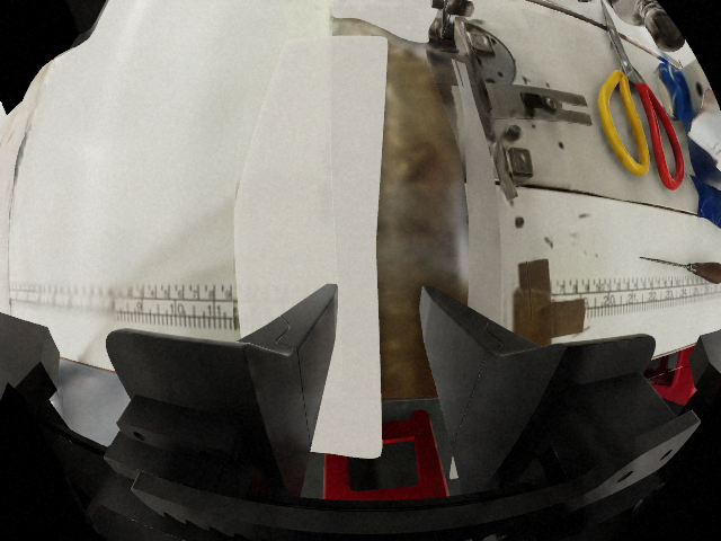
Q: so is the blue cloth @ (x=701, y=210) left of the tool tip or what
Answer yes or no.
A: No
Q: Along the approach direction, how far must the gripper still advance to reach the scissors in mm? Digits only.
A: 61
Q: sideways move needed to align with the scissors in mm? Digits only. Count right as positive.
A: 169
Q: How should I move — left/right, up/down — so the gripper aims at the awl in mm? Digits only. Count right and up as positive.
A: [268, 4]
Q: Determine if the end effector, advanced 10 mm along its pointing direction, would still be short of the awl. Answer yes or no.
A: Yes
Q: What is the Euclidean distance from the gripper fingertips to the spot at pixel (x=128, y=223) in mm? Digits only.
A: 158
